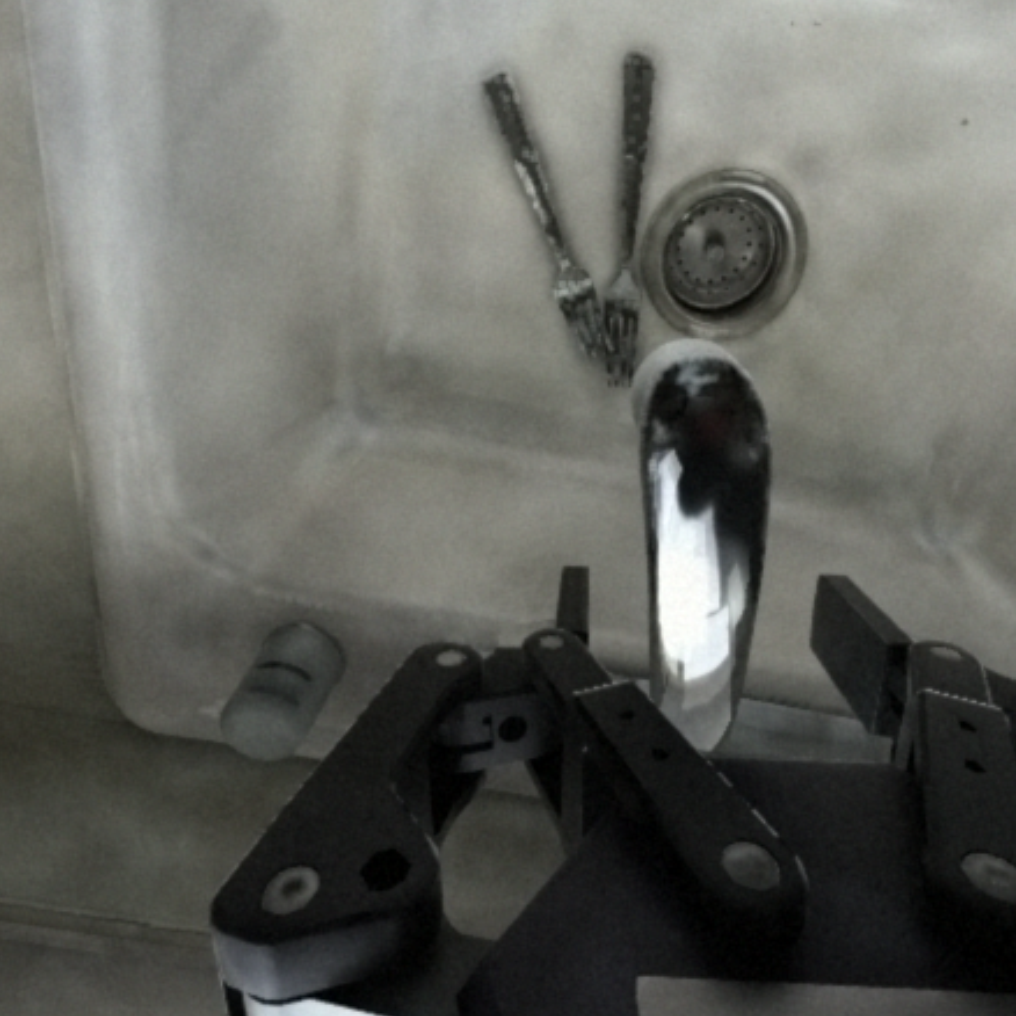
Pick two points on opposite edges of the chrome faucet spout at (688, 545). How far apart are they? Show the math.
Actual size: about 2.5 cm
Edge pixels: (647, 548), (765, 540)
Size in pixels = sqrt((765 - 647)^2 + (548 - 540)^2) = 118 px
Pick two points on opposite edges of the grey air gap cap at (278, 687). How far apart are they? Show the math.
Actual size: about 4.0 cm
Edge pixels: (248, 670), (319, 711)
Size in pixels = sqrt((319 - 248)^2 + (711 - 670)^2) = 82 px
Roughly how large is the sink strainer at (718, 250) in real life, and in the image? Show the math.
Actual size: about 7.5 cm
Edge pixels: (684, 216), (755, 287)
Size in pixels = sqrt((755 - 684)^2 + (287 - 216)^2) = 100 px
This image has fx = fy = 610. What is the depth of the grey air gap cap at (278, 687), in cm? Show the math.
Distance = focal length * actual size / size in pixels = 610 * 4.0 / 82 = 29.8 cm
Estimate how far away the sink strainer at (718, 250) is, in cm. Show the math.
Distance = focal length * actual size / size in pixels = 610 * 7.5 / 100 = 45.8 cm
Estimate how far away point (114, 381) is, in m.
0.26
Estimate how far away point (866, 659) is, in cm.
13.0
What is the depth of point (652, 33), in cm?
37.1
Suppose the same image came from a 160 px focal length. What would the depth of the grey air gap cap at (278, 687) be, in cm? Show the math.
Distance = focal length * actual size / size in pixels = 160 * 4.0 / 82 = 7.8 cm
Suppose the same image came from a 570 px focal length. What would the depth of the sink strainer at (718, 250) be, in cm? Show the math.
Distance = focal length * actual size / size in pixels = 570 * 7.5 / 100 = 42.8 cm
